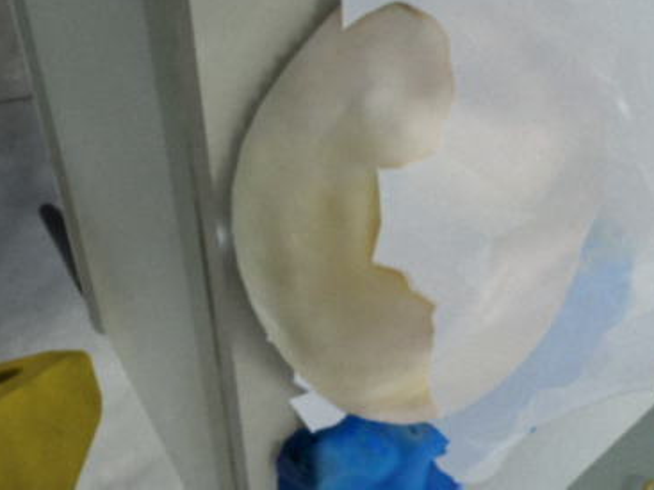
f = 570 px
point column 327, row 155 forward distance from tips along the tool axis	3.2 cm
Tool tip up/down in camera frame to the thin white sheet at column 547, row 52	Up
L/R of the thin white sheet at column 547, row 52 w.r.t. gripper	Right
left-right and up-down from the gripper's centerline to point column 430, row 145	Right 1.0 cm; up 2.6 cm
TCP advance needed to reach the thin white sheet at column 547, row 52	4.0 cm
